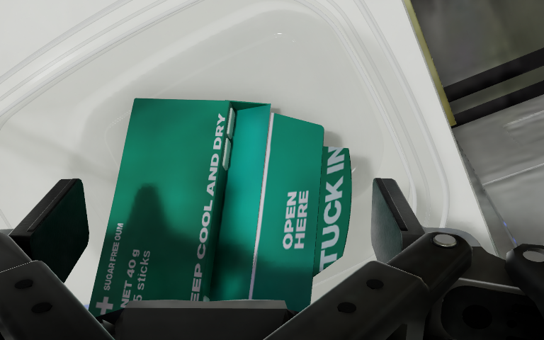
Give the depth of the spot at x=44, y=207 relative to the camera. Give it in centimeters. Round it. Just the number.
14
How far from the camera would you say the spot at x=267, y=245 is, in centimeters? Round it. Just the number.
19
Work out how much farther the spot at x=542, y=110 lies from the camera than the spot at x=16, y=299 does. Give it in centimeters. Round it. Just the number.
80
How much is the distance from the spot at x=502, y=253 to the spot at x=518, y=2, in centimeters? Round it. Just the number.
61
